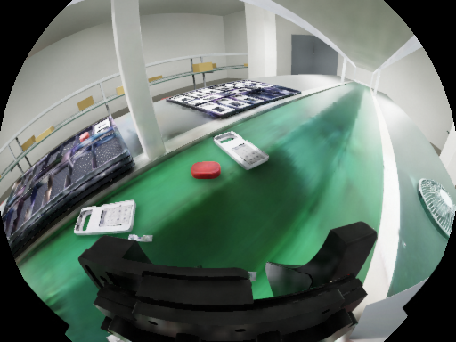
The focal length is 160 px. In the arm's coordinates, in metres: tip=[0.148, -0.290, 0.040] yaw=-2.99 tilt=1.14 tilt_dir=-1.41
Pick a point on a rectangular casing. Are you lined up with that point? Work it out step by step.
Rectangular casing: at (230, 134)
Going straight down, the gripper lands at: (235, 274)
Offset right in the image: about 0.010 m (measured in the arm's xy plane; from this camera angle, the point appears left of the landing spot)
Offset up in the image: about 0.321 m
Image right, in the arm's axes = (cos(yaw), sin(yaw)) = (cos(-2.99), sin(-2.99)) = (-0.989, -0.151)
Image up, in the arm's axes = (-sin(yaw), cos(yaw)) = (0.151, -0.989)
Move = offset right * image right + offset up * image up = 0.010 * (-0.989, -0.151) + 0.321 * (0.151, -0.989) = (0.039, -0.319) m
Target = tip + move = (0.148, -0.290) + (0.039, -0.319) = (0.187, -0.609) m
Length of the move = sqrt(0.039^2 + (-0.319)^2) = 0.321 m
Lined up (within 0.02 m)? 0.321 >= 0.02, so no
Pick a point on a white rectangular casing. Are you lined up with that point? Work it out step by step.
White rectangular casing: at (105, 230)
Going straight down, the gripper lands at: (235, 274)
Offset right in the image: about -0.201 m
Offset up in the image: about 0.048 m
Image right, in the arm's axes = (cos(yaw), sin(yaw)) = (cos(-2.99), sin(-2.99)) = (-0.989, -0.151)
Image up, in the arm's axes = (-sin(yaw), cos(yaw)) = (0.151, -0.989)
Move = offset right * image right + offset up * image up = -0.201 * (-0.989, -0.151) + 0.048 * (0.151, -0.989) = (0.206, -0.017) m
Target = tip + move = (0.148, -0.290) + (0.206, -0.017) = (0.354, -0.307) m
Length of the move = sqrt(0.206^2 + (-0.017)^2) = 0.207 m
Lined up (within 0.02 m)? 0.207 >= 0.02, so no
